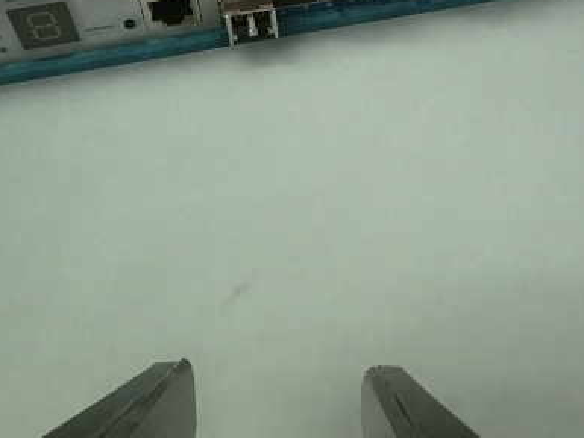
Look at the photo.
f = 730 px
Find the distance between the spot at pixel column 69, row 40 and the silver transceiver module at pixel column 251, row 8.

Estimated: 5.5 centimeters.

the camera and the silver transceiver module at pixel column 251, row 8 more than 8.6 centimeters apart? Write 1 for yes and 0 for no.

1

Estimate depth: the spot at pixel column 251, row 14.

Somewhere near 20.5 centimeters.

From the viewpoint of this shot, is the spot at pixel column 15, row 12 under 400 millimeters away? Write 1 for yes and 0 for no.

1

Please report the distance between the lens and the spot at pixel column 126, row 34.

21.6 centimeters, roughly.

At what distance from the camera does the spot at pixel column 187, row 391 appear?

10.2 centimeters.

